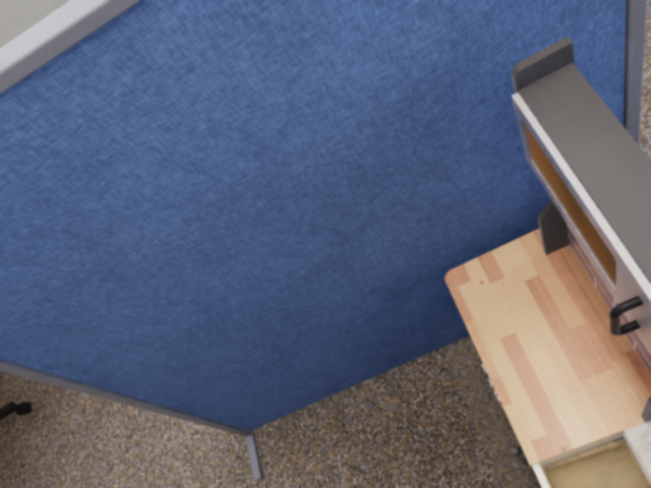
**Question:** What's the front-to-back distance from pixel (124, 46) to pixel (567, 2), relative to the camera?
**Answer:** Roughly 4.6 in farther from the camera.

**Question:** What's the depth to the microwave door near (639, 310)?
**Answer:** That's 23.6 in.

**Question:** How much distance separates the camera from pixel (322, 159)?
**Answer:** I'd say 33.1 in.

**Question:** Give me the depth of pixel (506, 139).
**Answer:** I'd estimate 36.3 in.

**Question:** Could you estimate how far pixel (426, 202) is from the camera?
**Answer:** I'd say 39.6 in.

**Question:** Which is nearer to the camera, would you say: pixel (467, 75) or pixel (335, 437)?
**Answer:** Pixel (467, 75) is closest.

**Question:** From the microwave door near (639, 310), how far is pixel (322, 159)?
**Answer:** About 18.0 in, straight-line.

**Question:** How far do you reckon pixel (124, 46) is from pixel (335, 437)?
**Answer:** Straight line: 52.9 in.

